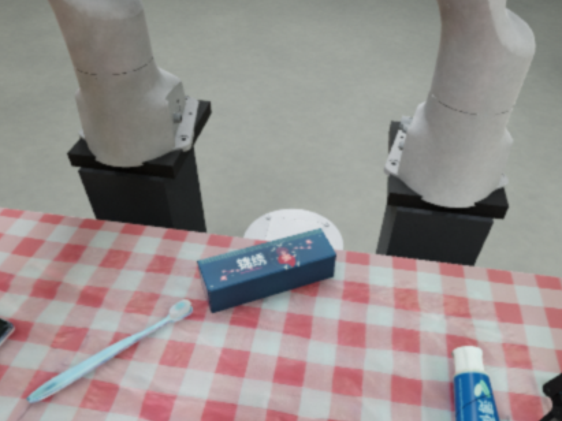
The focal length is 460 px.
A gripper closing on the dark blue box at pixel 312,260 needs an opening of about 6.3 centimeters.
From the light blue toothbrush at pixel 110,351 to the dark blue box at pixel 312,260 it is 24.3 centimeters.
